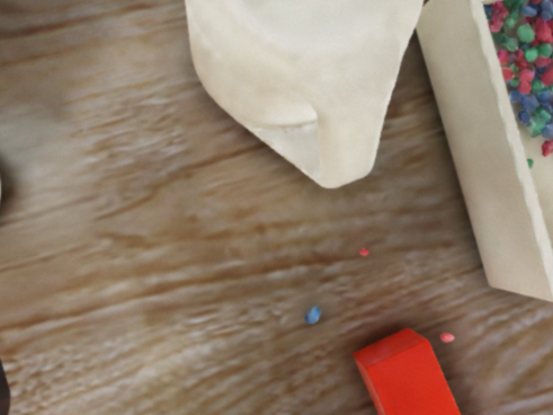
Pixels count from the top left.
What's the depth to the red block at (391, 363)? 28 centimetres
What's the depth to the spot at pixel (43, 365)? 29 centimetres
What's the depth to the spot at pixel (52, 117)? 30 centimetres
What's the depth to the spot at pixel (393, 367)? 28 centimetres
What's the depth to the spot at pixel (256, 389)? 30 centimetres
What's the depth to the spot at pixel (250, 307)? 30 centimetres
